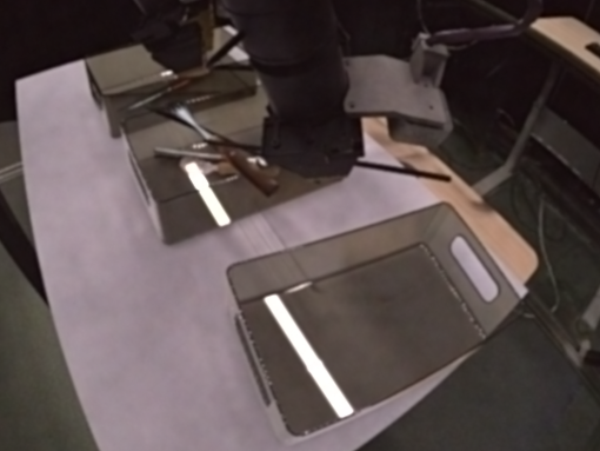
### I'm trying to tell which is farther from the camera, the surface at (299, 80) or the utensil at (186, 165).
The utensil at (186, 165), by depth.

### What's the depth of the black chopstick at (381, 166) in this frame?
I'd say 34.0 centimetres.

### What's the range from the camera to the smoky clear plastic bin at (388, 300)?
The camera is 40.4 centimetres from the smoky clear plastic bin at (388, 300).

### Give an estimate of the distance between the black chopstick at (381, 166) and the utensil at (186, 165).
~25.5 centimetres

